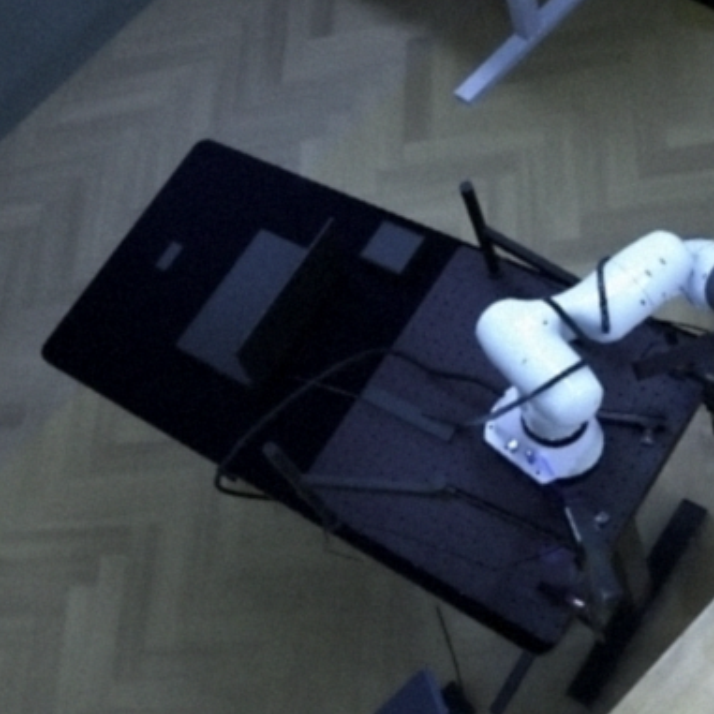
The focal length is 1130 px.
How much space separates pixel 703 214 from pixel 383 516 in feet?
5.40

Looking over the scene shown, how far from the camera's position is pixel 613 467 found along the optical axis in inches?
84.55

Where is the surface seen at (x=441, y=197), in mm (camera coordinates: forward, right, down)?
(3653, 268, -511)

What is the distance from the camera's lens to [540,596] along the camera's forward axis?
2.07 m

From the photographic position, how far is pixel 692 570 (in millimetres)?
2900

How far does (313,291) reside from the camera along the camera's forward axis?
8.008 feet

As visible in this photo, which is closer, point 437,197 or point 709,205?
point 709,205

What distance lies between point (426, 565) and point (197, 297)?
0.87 metres

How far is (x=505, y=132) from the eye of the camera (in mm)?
3701

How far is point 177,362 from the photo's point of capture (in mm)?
2560

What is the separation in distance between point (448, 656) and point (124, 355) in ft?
3.81

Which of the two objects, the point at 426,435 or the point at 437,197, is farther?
the point at 437,197

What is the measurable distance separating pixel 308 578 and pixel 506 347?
4.977 feet

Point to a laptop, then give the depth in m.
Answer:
(265, 276), 2.578 m

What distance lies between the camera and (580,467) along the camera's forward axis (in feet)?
6.93

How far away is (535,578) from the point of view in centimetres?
209.3

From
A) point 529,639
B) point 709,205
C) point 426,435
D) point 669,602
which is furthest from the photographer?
point 709,205

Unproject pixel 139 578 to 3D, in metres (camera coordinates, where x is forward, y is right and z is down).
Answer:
(3.329, -0.645, 0.655)
